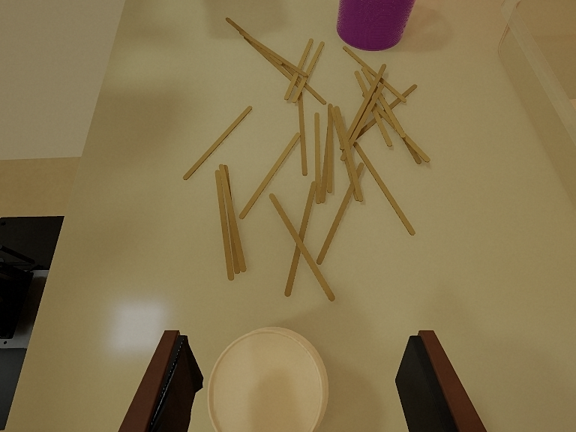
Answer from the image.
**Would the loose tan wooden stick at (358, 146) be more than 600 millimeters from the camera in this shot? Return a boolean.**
False

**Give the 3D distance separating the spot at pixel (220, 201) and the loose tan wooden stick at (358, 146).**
Roughly 143 millimeters

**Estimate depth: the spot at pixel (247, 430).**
Roughly 138 millimeters

